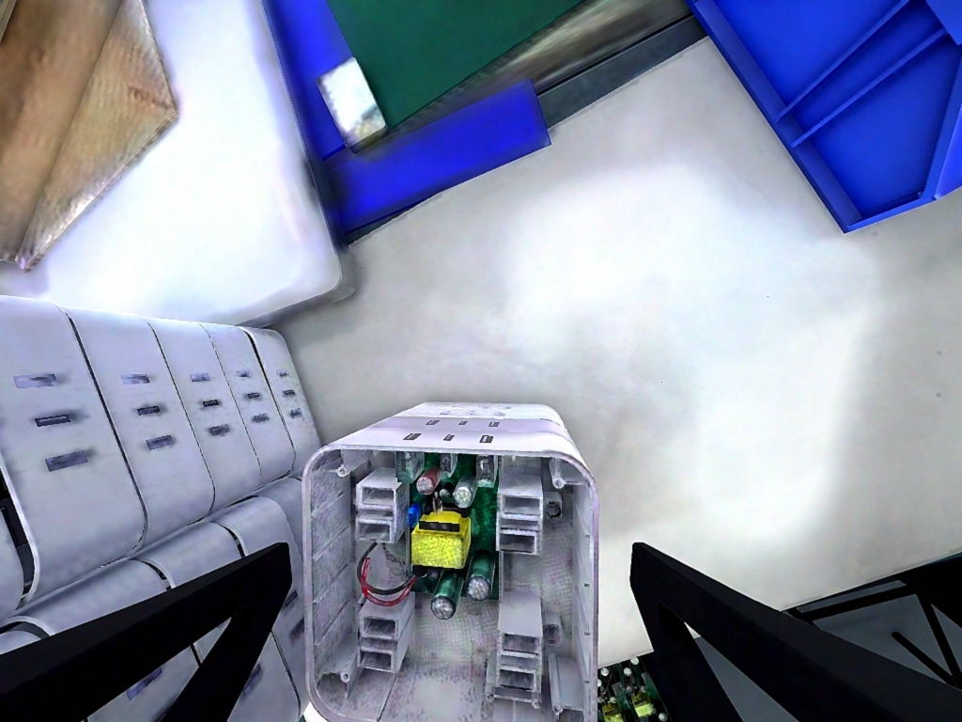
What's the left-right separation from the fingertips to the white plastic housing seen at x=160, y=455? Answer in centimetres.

left 11.3 cm

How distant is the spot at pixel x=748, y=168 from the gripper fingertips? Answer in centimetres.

23.4 cm

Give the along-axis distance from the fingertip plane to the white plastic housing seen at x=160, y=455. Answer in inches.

1.1 in

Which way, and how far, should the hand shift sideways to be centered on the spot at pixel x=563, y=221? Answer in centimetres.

right 5.3 cm

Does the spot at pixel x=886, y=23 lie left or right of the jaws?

right

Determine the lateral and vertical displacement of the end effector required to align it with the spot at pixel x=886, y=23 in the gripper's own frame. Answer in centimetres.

right 15.5 cm, up 17.6 cm

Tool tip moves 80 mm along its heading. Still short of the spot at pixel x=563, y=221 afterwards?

yes

